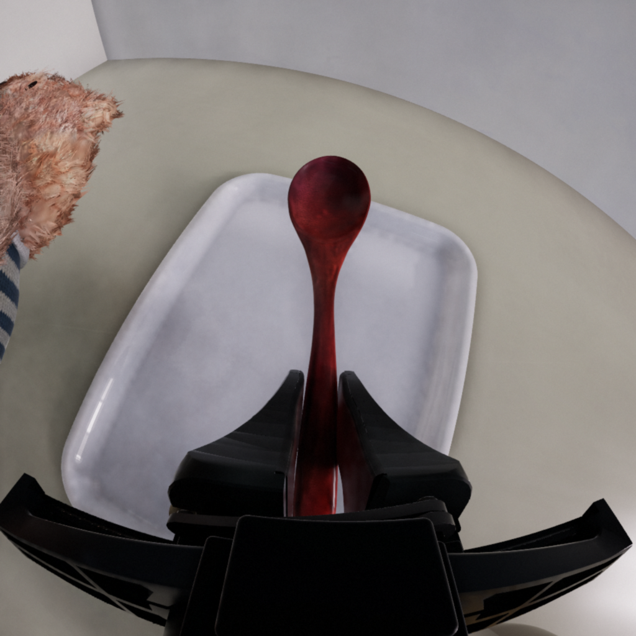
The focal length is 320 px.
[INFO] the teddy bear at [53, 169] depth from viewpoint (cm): 9
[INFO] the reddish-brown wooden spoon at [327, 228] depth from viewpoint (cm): 15
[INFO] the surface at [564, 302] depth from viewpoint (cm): 20
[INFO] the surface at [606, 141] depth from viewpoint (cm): 21
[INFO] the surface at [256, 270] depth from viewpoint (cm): 19
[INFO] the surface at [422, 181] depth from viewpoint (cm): 25
